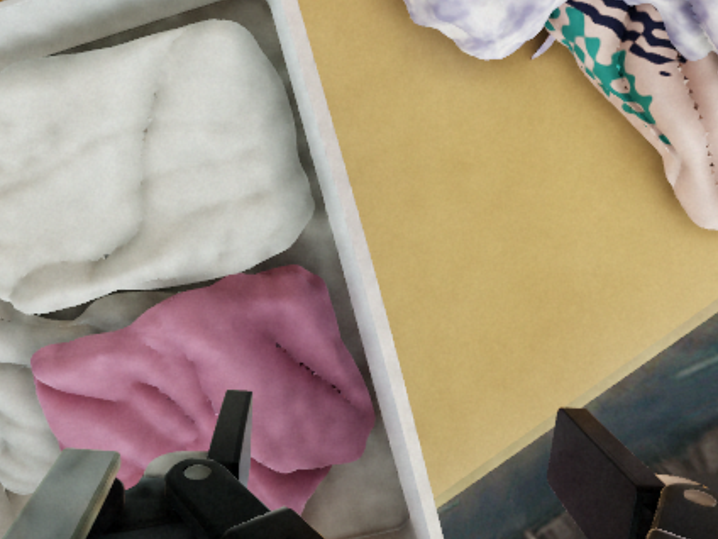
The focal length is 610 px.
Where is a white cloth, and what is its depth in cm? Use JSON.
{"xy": [183, 155], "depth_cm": 30.1}
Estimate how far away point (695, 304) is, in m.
0.385
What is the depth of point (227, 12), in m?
0.348
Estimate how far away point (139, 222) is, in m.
0.324
